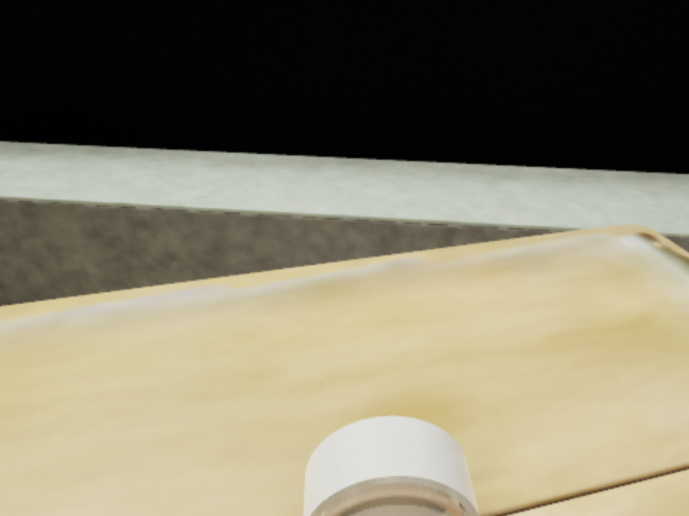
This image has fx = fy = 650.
Query: The point at (153, 231) is how far from the camera (meters)? Use a full sentence.
Result: From the viewpoint of this photo, the point at (153, 231) is 0.449 metres away.
Query: please estimate depth for the point at (571, 220)
(Unit: meters) Use a full sentence.
Result: Looking through the camera, the point at (571, 220) is about 0.408 metres away.
Query: At what distance from the camera does the point at (220, 315) appear (meters)? Use a full sentence.
Result: The distance between the lens and the point at (220, 315) is 0.259 metres.
Query: Camera-to-point at (557, 36) range (meters)? Use a full sentence.
Result: The camera sees the point at (557, 36) at a depth of 0.475 metres.
Query: Depth reading at the point at (414, 146) (meters)? Use a full sentence.
Result: In camera coordinates, the point at (414, 146) has a depth of 0.530 metres.
Query: Is the point at (465, 502) more distant from the camera than 0.067 metres?
Result: Yes
Query: How far back from the lens is the point at (354, 231) (meters)? Use a full sentence.
Result: Along the camera's viewing axis, the point at (354, 231) is 0.425 metres out.
